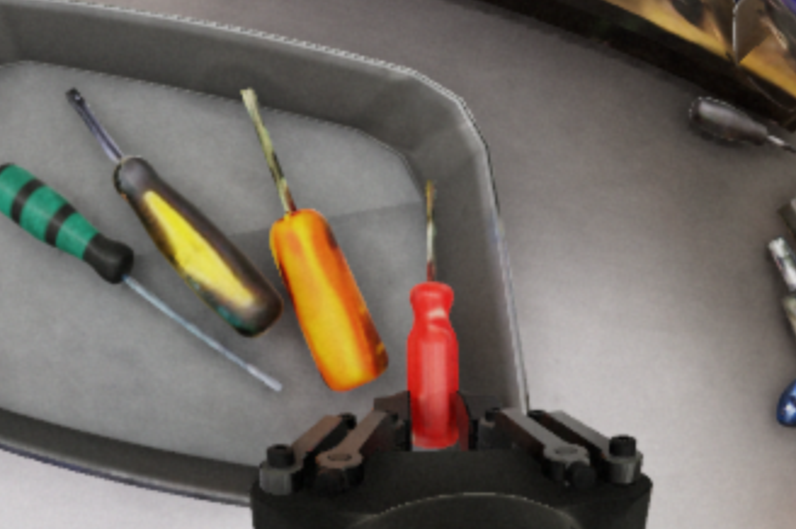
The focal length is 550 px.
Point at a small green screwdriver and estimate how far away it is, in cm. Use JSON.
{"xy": [44, 214], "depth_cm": 22.6}
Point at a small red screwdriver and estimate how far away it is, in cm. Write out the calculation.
Location: (430, 323)
Edges: (433, 179), (433, 448)
Apparent size = 448 - 179 = 269 px
Physical size ≈ 11.6 cm
Distance from the camera = focal length · physical size / apparent size = 550 · 11.6 / 269 = 23.7 cm
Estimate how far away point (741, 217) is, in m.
0.446
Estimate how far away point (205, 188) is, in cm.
29.0
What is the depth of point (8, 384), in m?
0.214
